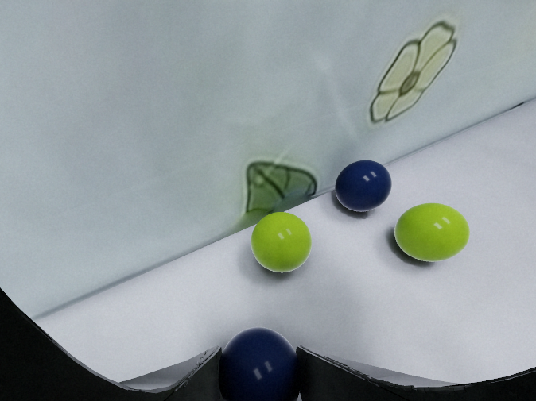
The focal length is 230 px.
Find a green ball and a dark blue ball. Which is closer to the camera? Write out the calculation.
Green ball: at (437, 237), depth ≈ 11.8 cm
Dark blue ball: at (266, 356), depth ≈ 8.4 cm
Compare the depths: 8.4 < 11.8
Answer: dark blue ball
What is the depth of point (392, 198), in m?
0.172
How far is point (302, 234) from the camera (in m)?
0.116
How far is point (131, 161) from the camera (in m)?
0.088
